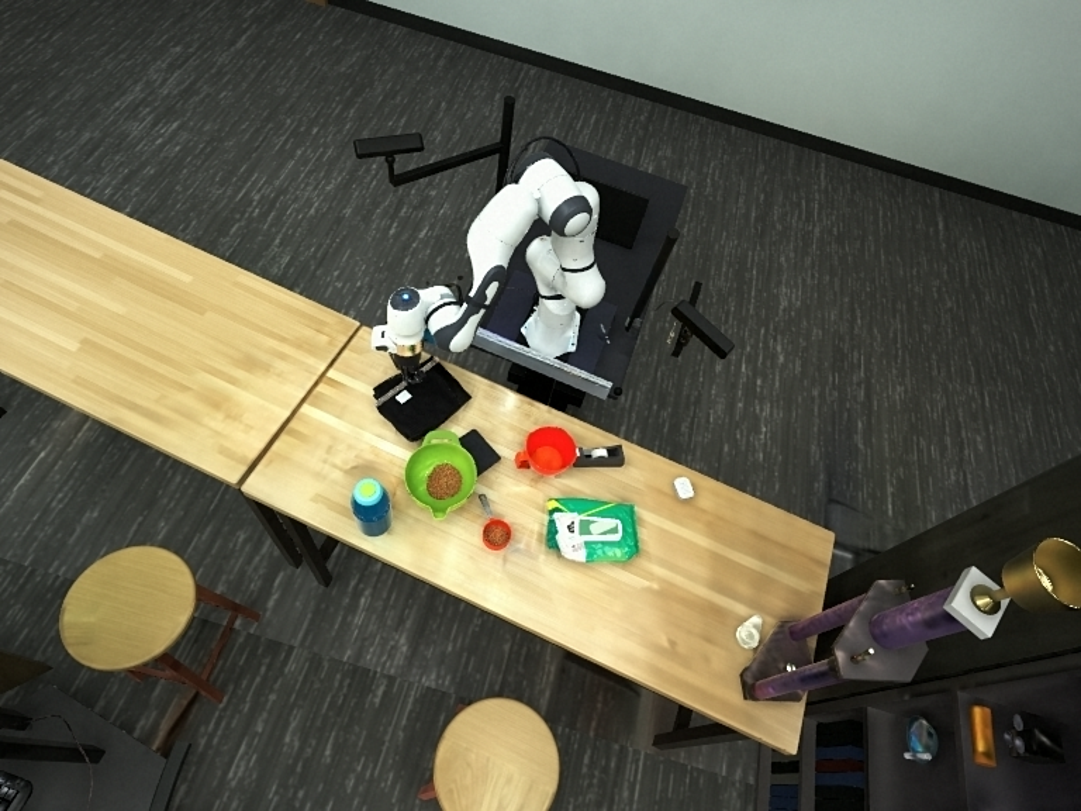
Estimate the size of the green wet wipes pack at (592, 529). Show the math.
Actual size ~ 24.4 cm
Opposite edges: (547, 528), (637, 531)
Size in pixels = sqrt((637 - 547)**2 + (531 - 528)**2) = 90 px
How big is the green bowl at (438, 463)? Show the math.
Actual size ~ 19.4 cm
Opposite edges: (413, 500), (465, 449)
Size in pixels = sqrt((465 - 413)**2 + (500 - 449)**2) = 73 px
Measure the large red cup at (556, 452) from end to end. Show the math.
Actual size ~ 14.0 cm
Opposite edges: (526, 445), (575, 457)
Size in pixels = sqrt((575 - 526)**2 + (457 - 445)**2) = 50 px
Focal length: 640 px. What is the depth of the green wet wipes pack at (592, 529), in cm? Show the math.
Distance from the camera = focal length * actual size / size in pixels = 640 * 24.4 / 90 = 173.5 cm
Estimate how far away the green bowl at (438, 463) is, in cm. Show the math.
Distance from the camera = focal length * actual size / size in pixels = 640 * 19.4 / 73 = 170.1 cm
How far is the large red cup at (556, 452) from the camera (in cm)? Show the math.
Distance from the camera = focal length * actual size / size in pixels = 640 * 14.0 / 50 = 179.2 cm
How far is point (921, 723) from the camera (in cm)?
164.5
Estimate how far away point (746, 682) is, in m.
1.56
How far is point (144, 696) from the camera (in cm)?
220.5
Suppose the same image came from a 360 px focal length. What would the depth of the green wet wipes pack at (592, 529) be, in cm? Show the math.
Distance from the camera = focal length * actual size / size in pixels = 360 * 24.4 / 90 = 97.6 cm
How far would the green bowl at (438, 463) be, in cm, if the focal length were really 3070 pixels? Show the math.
Distance from the camera = focal length * actual size / size in pixels = 3070 * 19.4 / 73 = 815.9 cm
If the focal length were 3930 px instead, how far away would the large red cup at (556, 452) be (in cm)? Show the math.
Distance from the camera = focal length * actual size / size in pixels = 3930 * 14.0 / 50 = 1100.4 cm
